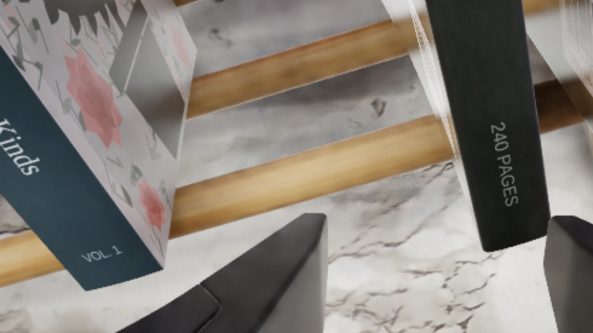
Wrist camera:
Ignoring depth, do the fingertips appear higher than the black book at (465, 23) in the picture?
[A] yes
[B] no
B
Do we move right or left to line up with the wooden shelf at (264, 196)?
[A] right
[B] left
B
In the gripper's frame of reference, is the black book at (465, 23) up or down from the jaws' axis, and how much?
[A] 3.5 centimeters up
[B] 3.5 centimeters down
A
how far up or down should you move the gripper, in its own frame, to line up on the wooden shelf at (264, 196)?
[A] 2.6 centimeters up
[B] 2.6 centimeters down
B
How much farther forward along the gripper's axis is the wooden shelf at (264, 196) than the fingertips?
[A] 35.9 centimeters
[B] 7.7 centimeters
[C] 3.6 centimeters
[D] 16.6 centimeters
B
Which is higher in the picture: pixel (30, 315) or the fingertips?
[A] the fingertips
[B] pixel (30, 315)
A
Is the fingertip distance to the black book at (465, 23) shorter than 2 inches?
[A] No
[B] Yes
B
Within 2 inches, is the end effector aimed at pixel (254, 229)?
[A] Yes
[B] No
B
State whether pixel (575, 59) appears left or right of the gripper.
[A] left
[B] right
B
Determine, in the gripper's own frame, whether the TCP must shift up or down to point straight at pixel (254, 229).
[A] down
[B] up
A
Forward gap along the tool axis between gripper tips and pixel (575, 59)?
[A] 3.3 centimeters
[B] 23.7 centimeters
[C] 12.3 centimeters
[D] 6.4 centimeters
D
